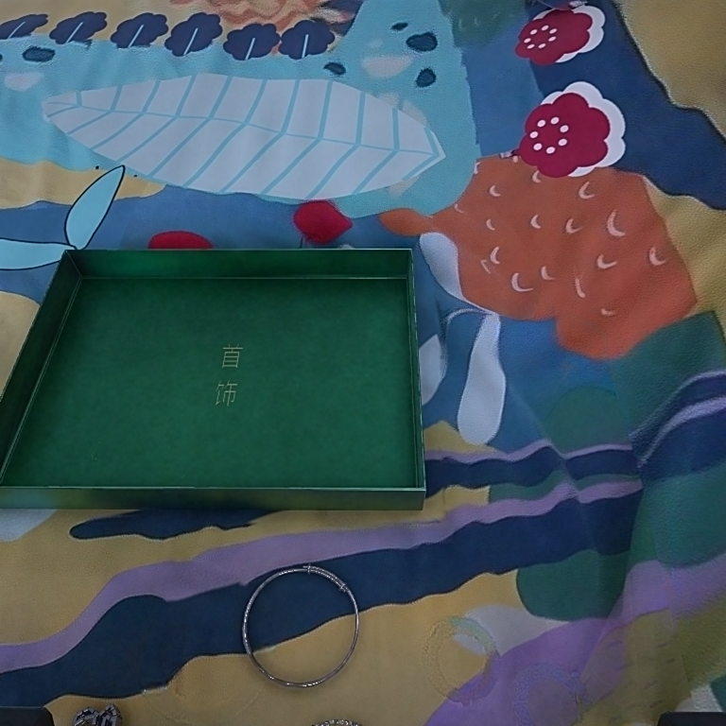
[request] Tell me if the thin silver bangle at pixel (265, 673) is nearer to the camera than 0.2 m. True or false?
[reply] false
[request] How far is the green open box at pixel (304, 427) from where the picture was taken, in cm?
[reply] 43.2 cm
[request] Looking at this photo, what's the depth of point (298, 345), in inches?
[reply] 18.8 in
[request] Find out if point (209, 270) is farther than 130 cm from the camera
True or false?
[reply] false
